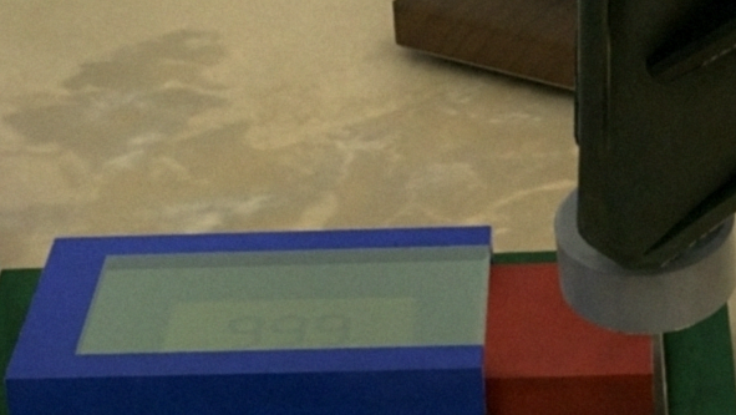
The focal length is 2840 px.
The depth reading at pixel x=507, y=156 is 55.6 cm.
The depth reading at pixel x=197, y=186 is 55.4 cm.
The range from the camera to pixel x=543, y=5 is 58.5 cm.
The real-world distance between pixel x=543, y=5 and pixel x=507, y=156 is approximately 4.4 cm.
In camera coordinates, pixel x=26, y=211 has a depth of 54.9 cm.
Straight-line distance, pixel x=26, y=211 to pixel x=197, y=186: 3.3 cm.
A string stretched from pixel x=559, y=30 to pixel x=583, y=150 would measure 19.5 cm.
